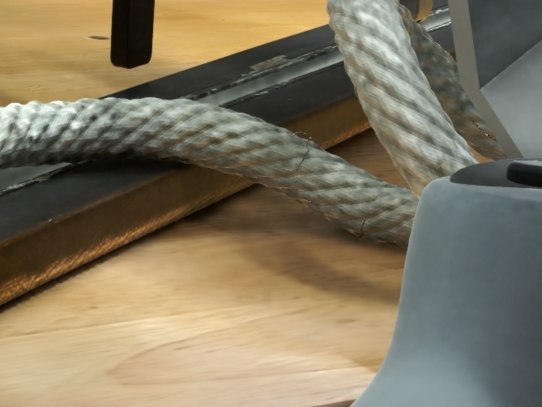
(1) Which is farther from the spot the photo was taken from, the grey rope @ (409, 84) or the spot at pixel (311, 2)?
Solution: The spot at pixel (311, 2).
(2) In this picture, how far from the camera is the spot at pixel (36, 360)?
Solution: 489 mm.
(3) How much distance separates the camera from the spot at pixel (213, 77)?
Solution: 765 mm.
